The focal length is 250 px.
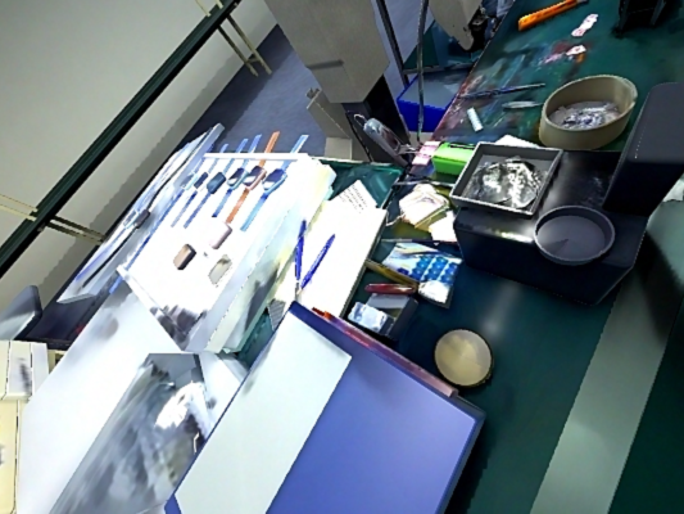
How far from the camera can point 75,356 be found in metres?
0.70

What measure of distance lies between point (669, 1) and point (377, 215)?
0.50 metres

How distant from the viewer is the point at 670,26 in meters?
0.30

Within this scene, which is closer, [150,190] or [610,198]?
[610,198]

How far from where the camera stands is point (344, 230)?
0.43 metres

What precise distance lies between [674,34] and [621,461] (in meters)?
0.52

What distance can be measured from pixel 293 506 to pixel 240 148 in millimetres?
626

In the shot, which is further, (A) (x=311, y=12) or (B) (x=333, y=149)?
(B) (x=333, y=149)

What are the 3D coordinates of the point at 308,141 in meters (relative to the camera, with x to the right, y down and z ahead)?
(-0.258, -0.979, 2.183)

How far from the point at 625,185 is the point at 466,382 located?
0.20 metres

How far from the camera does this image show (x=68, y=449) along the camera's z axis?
1.730ft

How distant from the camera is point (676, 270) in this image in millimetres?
209

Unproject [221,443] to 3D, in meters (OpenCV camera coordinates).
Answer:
(-0.122, 0.193, 0.277)

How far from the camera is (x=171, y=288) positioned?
1.587 ft

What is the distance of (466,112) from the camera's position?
0.43 metres

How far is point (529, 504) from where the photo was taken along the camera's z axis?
203 mm

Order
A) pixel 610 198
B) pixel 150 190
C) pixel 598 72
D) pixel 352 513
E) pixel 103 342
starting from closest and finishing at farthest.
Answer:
pixel 610 198 < pixel 352 513 < pixel 598 72 < pixel 103 342 < pixel 150 190

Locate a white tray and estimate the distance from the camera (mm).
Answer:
(202,305), 410 mm
